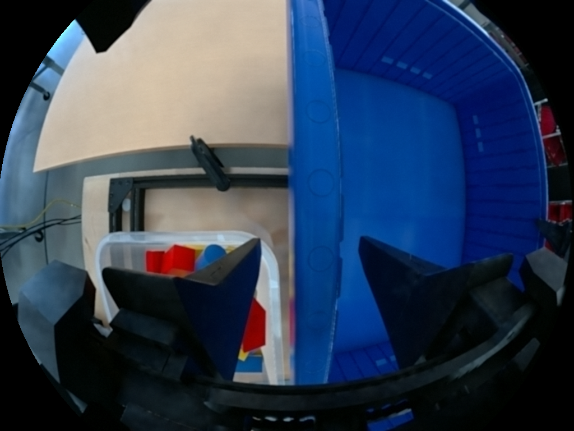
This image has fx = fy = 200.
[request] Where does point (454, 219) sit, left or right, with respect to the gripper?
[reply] right
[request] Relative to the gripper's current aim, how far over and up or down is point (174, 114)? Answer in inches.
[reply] left 8.7 in, then up 4.9 in
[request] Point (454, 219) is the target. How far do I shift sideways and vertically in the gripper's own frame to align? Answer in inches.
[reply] right 13.1 in, then down 2.5 in
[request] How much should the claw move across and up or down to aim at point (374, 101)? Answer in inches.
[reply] right 5.2 in, then up 5.4 in
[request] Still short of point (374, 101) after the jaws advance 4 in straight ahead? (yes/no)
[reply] yes
